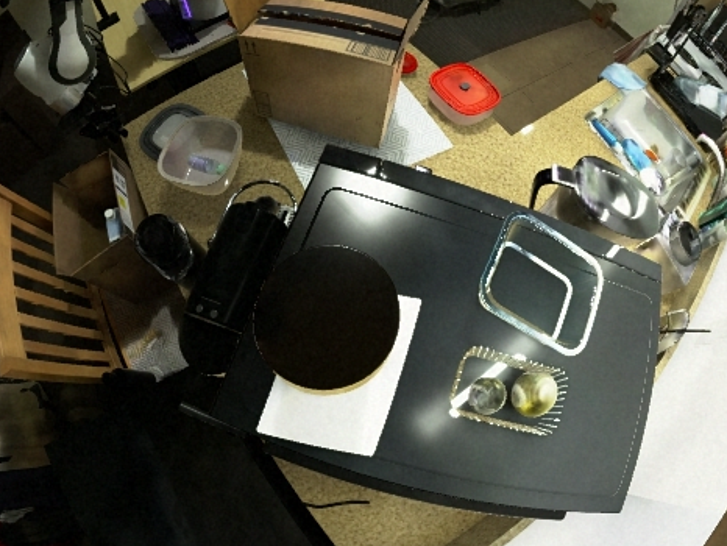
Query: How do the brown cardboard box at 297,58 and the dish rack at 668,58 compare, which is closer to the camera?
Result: the brown cardboard box
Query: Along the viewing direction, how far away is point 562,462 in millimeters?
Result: 333 millimetres
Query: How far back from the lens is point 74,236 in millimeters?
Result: 635 millimetres
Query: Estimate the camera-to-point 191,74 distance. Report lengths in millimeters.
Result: 921 millimetres
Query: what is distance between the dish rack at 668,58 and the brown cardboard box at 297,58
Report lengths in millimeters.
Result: 1477 millimetres
